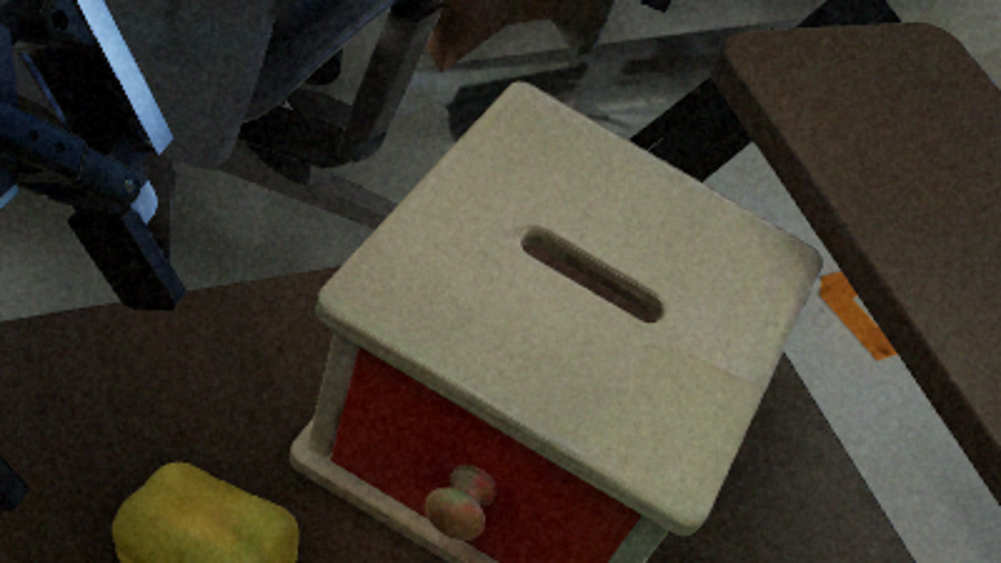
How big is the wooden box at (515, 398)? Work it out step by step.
True size ~ 18.2 cm
Edges: (428, 550), (656, 157)
Size in the image = sqrt((656 - 428)**2 + (550 - 157)**2) = 454 px
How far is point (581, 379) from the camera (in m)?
0.390
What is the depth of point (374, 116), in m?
0.964
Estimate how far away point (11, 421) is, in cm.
43.5
